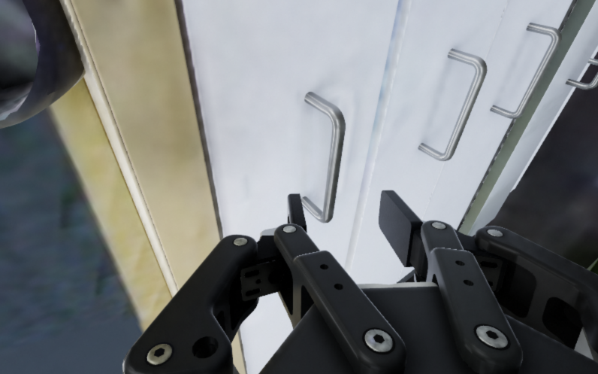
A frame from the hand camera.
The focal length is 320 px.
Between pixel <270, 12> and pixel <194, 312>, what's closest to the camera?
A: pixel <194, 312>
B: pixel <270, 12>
A: pixel <194, 312>
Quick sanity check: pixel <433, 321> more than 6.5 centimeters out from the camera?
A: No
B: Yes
B: Yes
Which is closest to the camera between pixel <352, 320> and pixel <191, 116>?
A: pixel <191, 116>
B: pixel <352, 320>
B: pixel <352, 320>
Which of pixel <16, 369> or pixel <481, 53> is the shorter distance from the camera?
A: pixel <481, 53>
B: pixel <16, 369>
B: pixel <16, 369>
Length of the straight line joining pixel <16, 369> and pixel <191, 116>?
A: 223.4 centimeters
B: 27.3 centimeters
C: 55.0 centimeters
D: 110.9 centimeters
B: 27.3 centimeters
